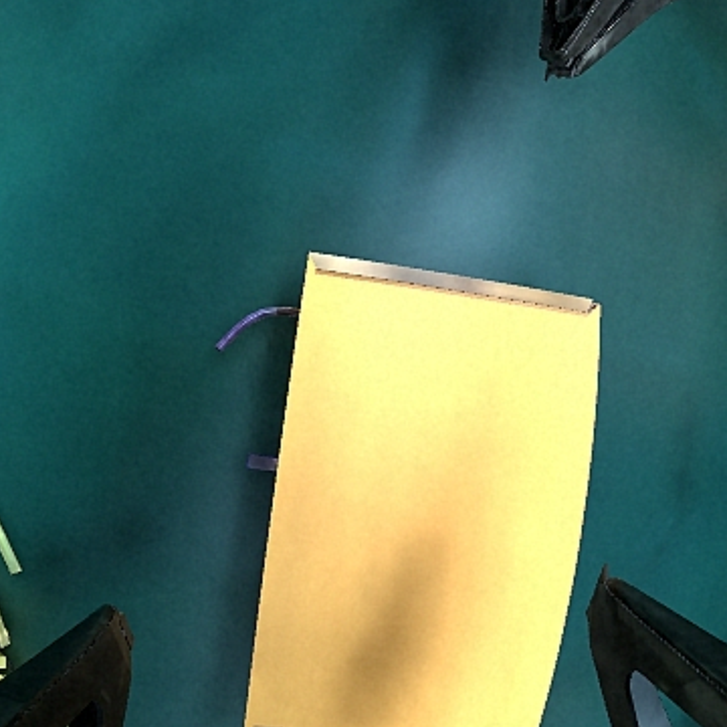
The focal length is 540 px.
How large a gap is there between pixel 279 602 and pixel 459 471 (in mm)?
74

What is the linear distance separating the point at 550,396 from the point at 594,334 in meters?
0.030

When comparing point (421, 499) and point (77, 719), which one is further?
point (421, 499)

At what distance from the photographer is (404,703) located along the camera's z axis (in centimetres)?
16.6

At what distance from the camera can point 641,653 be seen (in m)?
0.074

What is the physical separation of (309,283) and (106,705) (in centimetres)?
13.7

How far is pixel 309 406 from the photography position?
0.172 m

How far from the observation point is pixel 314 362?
17.4 centimetres

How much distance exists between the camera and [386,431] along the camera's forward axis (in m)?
0.175

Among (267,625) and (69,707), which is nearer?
(69,707)

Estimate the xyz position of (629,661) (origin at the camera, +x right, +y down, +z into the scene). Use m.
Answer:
(0.047, 0.054, 0.078)

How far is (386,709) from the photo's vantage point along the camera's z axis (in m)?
0.165

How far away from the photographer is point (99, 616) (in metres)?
0.083

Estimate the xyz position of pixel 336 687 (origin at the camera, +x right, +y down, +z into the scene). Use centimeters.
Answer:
(-0.8, 11.3, 16.3)

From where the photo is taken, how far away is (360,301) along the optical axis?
0.178m

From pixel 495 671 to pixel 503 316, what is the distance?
0.425 feet

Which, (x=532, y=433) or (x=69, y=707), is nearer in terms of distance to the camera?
(x=69, y=707)
